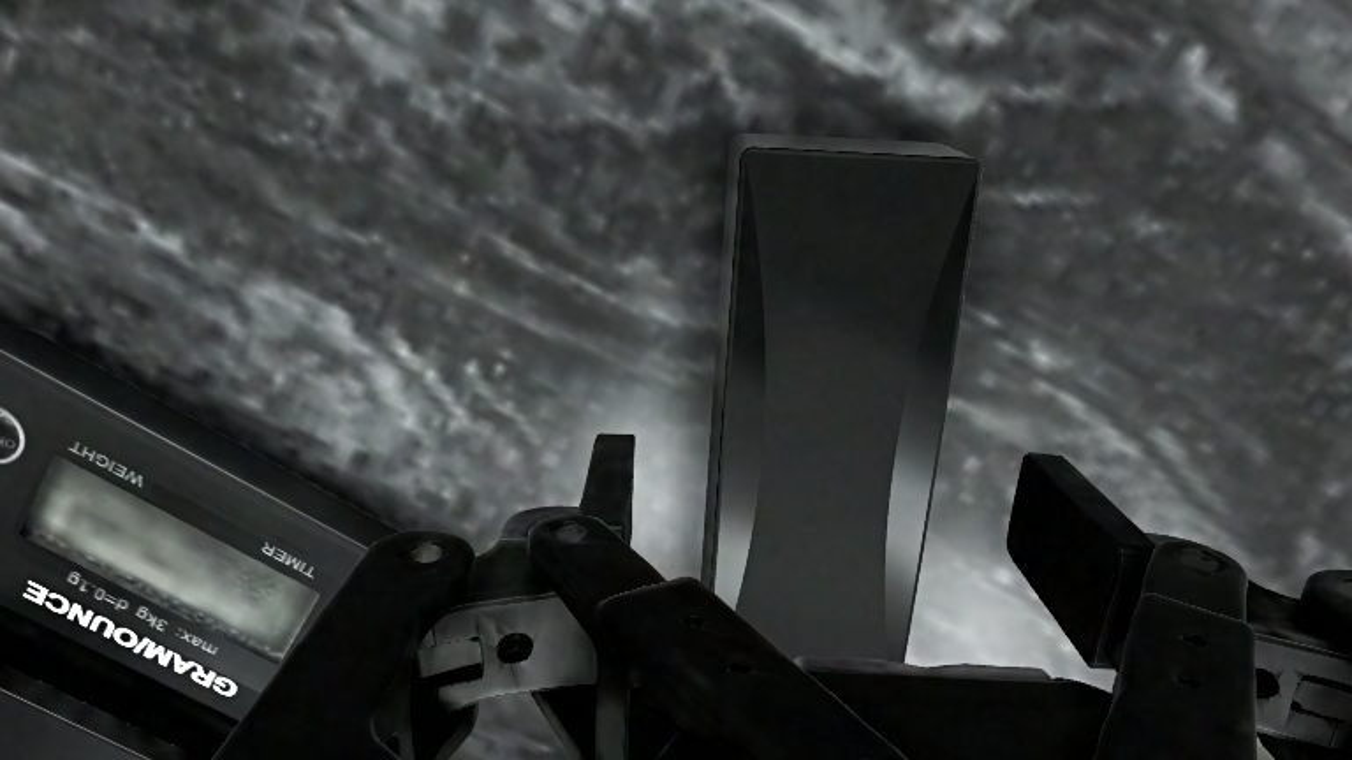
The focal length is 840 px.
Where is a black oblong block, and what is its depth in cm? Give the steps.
Location: (859, 488)
Edge pixels: (713, 391), (946, 407)
Apparent size = sqrt((946 - 713)**2 + (407 - 391)**2) = 234 px
Actual size ~ 4.5 cm
Depth = focal length * actual size / apparent size = 840 * 4.5 / 234 = 16.2 cm
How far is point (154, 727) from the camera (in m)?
0.206
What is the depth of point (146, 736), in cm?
19.6
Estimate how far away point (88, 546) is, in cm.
19.3
